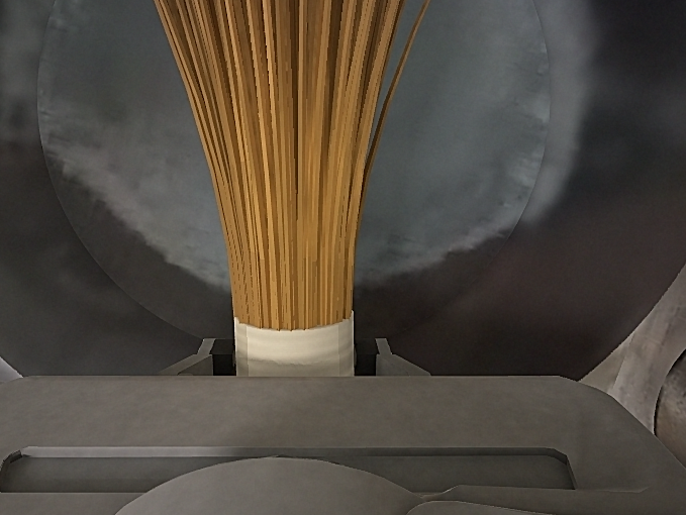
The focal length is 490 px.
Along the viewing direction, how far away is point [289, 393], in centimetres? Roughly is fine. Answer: Roughly 15 centimetres.
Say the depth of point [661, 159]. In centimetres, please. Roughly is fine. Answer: I'd say 27 centimetres.
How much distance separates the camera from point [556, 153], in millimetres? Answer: Roughly 303 millimetres from the viewpoint.
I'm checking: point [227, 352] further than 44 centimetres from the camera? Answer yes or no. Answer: No
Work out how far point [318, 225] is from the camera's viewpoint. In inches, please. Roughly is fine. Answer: The depth is 7 inches.
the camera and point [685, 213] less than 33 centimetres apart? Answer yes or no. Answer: Yes
